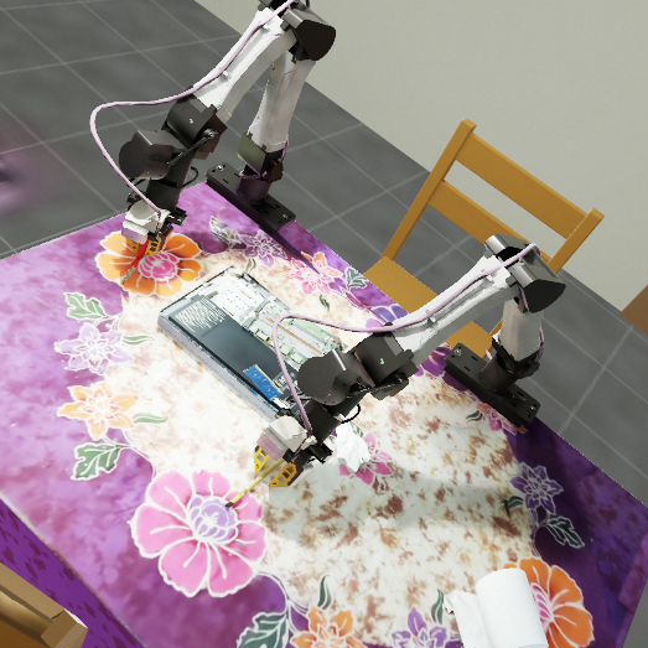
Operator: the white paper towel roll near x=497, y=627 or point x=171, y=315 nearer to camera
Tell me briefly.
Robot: The white paper towel roll near x=497, y=627 is nearer.
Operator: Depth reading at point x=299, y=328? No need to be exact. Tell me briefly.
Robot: It's 124 cm away.
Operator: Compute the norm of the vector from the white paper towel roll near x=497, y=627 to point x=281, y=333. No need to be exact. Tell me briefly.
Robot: Straight line: 57 cm.
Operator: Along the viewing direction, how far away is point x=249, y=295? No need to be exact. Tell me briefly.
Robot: Its depth is about 127 cm.
